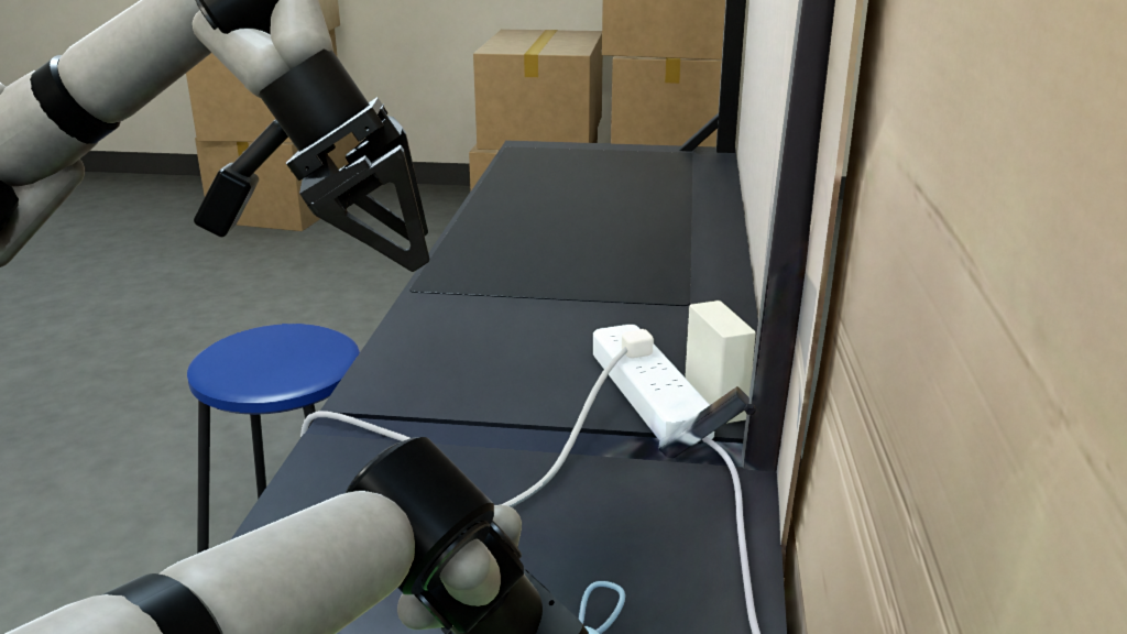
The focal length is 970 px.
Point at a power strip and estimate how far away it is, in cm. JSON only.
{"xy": [665, 405], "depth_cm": 105.0}
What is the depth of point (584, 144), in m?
2.156
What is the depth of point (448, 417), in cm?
109.8
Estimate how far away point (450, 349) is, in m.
1.252
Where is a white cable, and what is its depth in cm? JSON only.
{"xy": [747, 588], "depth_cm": 81.3}
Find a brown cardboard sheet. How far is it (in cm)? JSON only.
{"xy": [841, 72], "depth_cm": 74.0}
